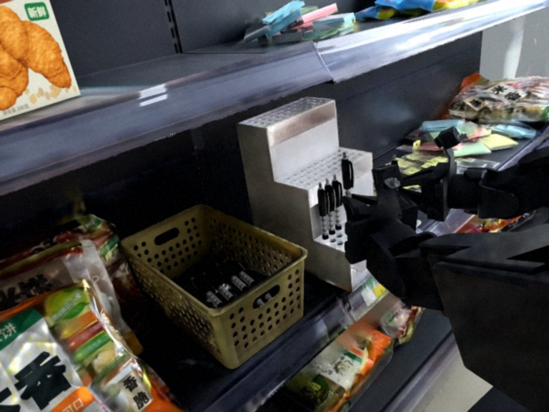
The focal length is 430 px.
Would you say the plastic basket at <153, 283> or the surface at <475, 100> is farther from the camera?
The surface at <475, 100>
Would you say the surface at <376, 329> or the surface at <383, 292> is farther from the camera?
The surface at <376, 329>
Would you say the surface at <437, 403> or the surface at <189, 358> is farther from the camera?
The surface at <437, 403>
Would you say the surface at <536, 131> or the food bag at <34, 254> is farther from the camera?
The surface at <536, 131>
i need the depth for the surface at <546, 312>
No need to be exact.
19 cm
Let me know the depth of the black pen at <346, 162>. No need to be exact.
61 cm
